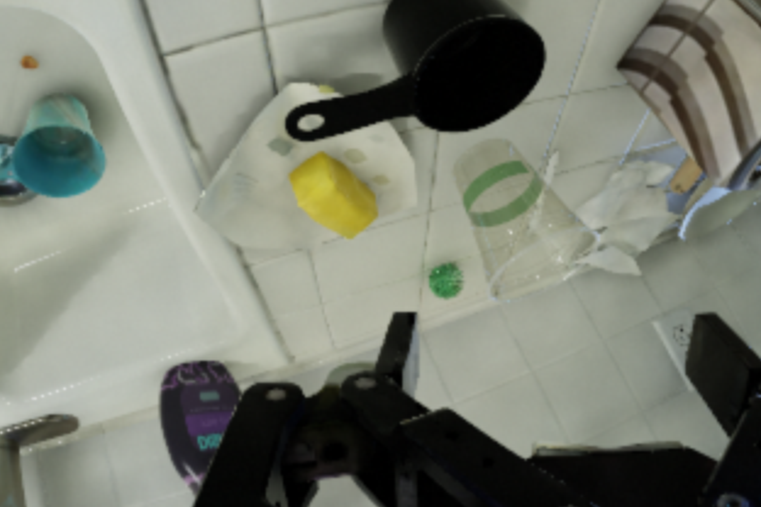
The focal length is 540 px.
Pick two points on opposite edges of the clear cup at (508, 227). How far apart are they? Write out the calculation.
Actual size ≈ 12.5 cm
Endpoints: (454, 170), (559, 282)
Size in pixels = √((559 − 454)² + (282 − 170)²) = 154 px
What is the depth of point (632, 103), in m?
0.463
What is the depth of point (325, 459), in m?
0.107
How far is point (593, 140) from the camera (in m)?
0.489
